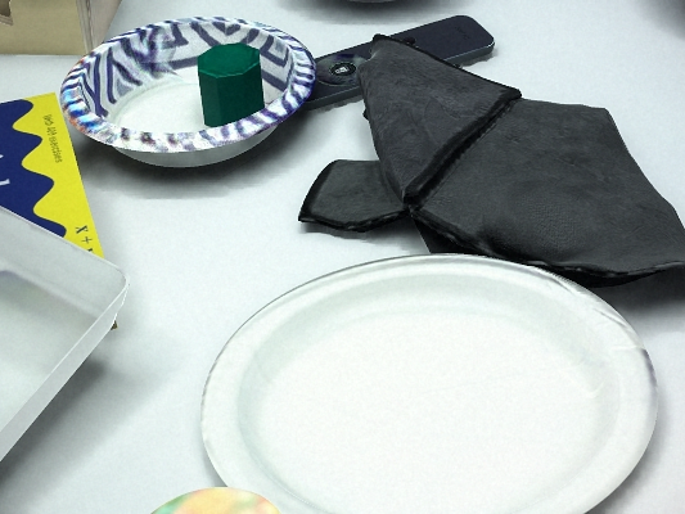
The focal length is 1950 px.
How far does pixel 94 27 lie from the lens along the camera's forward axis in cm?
125.0

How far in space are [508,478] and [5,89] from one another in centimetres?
48.0

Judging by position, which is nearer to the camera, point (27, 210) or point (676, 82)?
point (27, 210)

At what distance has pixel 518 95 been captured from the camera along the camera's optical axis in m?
1.120

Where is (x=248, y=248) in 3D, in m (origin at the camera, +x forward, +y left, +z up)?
(1.080, 0.052, 0.005)

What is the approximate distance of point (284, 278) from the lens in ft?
3.464

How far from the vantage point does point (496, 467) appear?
0.923 meters

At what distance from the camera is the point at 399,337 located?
1.006 metres

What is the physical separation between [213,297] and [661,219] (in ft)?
0.794

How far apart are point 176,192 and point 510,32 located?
0.256 meters

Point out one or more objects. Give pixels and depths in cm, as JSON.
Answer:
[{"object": "patterned bowl", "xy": [144, 84], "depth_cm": 121.5}, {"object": "dark gray cloth", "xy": [453, 136], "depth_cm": 108.2}]

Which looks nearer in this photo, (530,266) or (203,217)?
(530,266)

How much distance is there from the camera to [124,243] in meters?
1.093

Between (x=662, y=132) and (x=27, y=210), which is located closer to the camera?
(x=27, y=210)

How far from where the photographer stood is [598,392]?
0.957 metres

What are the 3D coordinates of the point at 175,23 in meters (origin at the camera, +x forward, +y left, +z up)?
(1.214, 0.104, 0.145)

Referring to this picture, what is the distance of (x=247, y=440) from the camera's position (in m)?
0.940

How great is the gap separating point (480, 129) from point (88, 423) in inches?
11.05
